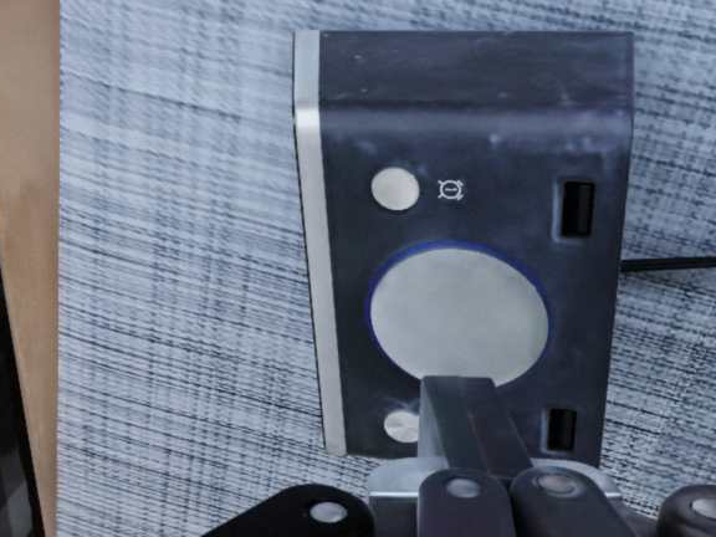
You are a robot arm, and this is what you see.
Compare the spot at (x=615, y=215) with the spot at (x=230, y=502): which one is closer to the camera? the spot at (x=615, y=215)
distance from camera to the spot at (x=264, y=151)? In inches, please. 11.1 inches
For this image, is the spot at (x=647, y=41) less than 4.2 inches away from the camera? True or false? false
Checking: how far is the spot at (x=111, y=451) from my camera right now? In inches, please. 14.2 inches
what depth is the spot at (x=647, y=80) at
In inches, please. 9.7 inches
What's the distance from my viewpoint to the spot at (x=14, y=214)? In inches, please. 12.4 inches
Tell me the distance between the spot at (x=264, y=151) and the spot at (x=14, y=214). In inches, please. 3.7 inches
